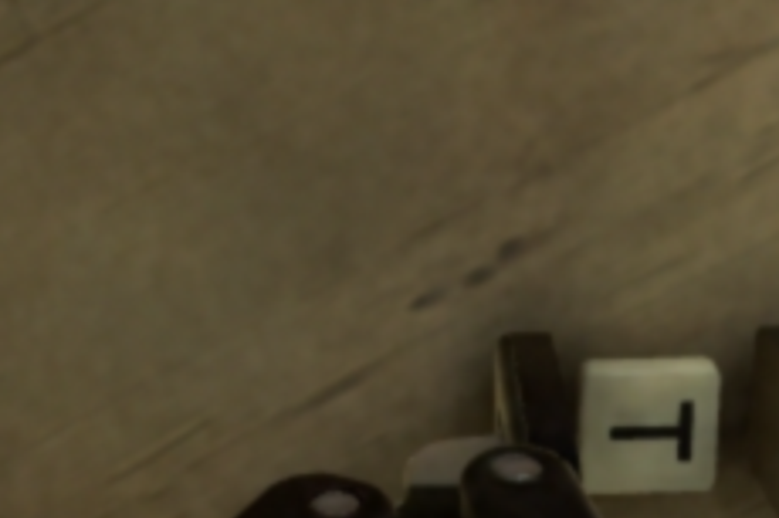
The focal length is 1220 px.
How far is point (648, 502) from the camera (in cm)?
17.7
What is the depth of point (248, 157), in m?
0.161
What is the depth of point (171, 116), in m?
0.159
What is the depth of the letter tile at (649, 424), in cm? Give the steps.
Real size ≈ 1.9 cm
Edge pixels: (580, 424), (717, 424)
Size in the image = 717 - 580 = 137 px
Distance = focal length · real size / size in the image = 1220 · 1.9 / 137 = 16.9 cm
